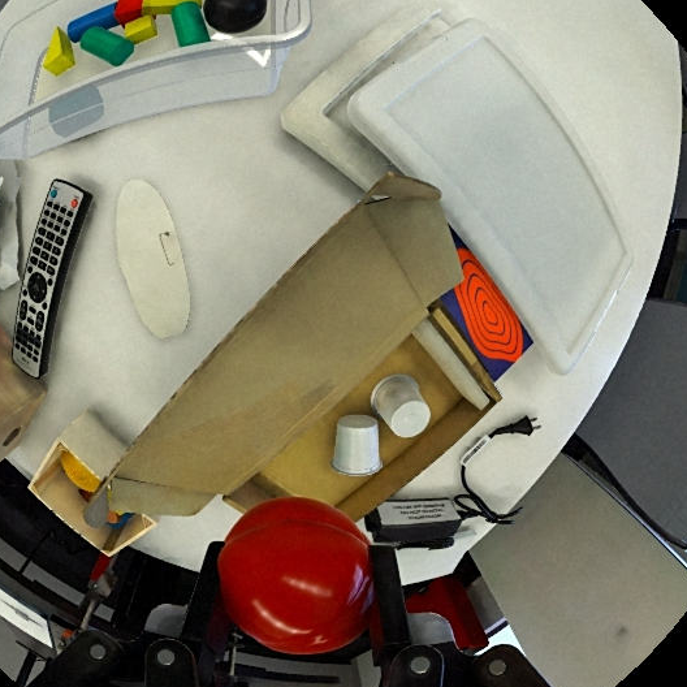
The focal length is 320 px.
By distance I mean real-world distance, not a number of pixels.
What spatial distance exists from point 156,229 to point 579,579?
1864 millimetres

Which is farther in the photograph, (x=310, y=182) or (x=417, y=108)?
(x=310, y=182)

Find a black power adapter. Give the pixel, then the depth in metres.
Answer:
(436, 517), 0.328 metres

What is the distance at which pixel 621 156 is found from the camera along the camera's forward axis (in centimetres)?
28.1

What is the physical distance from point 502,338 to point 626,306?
11.77 inches

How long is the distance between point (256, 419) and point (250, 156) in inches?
8.34

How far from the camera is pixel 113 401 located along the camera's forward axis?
26.6 centimetres

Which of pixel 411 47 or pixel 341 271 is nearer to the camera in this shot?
pixel 341 271

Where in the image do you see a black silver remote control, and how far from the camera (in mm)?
(39, 268), 195 mm

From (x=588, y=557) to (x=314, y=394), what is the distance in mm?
1670

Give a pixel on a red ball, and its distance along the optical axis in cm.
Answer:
[288,575], 6.5 cm

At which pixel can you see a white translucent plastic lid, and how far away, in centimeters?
[564,246], 24.7 centimeters

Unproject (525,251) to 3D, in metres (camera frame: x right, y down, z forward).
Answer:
(0.159, -0.077, 0.239)

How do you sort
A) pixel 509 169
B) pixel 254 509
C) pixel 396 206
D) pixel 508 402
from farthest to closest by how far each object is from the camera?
1. pixel 508 402
2. pixel 509 169
3. pixel 396 206
4. pixel 254 509

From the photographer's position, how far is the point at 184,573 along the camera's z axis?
132.5 centimetres

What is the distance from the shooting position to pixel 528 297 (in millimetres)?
245

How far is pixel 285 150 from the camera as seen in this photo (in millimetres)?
231

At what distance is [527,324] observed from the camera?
0.257 metres

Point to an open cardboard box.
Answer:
[305,329]

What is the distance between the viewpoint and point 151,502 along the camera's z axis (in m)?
0.206

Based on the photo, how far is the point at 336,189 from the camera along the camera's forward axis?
0.814 feet

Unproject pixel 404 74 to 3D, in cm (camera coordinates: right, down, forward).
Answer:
(5.1, -20.3, 17.9)
